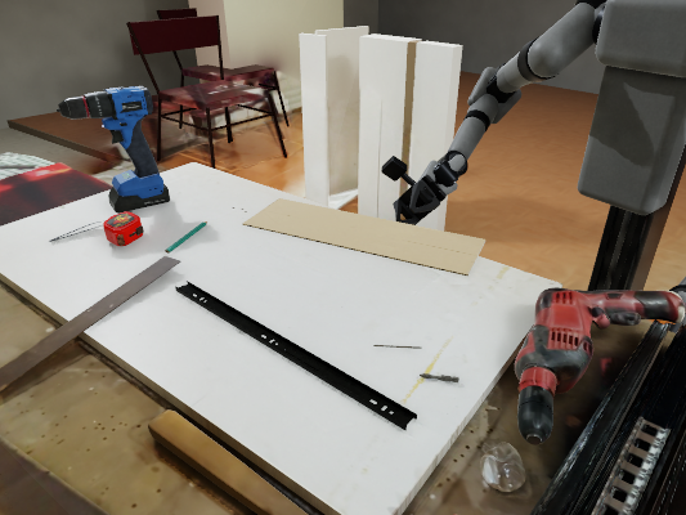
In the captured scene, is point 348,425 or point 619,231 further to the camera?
point 619,231

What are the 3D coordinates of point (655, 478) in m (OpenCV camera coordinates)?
(0.304, 0.215, 0.492)

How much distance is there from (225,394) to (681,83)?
934mm

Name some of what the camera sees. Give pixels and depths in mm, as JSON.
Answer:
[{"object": "red corded drill", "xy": [554, 348], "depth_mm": 637}, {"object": "blue cordless drill", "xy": [120, 112], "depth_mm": 1019}, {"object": "long black rail", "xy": [678, 501], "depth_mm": 478}, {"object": "large white panel", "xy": [398, 310], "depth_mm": 783}, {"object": "thin rectangular board", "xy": [422, 249], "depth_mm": 940}]

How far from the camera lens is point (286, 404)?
0.623 meters

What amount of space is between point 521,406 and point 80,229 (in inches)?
34.08

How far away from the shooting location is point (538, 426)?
21.93 inches

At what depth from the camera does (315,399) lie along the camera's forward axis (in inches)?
24.76

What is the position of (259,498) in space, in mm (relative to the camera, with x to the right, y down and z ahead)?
(-82, 237, 514)

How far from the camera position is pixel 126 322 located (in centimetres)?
76.8

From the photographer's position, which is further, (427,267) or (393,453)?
(427,267)

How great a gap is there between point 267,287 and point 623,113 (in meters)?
0.774

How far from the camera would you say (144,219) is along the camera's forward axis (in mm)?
1063

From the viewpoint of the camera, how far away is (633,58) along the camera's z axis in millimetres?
935

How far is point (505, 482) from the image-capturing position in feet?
1.777

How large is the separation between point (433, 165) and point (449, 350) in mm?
578

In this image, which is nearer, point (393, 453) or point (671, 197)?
point (393, 453)

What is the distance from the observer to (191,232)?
99.8cm
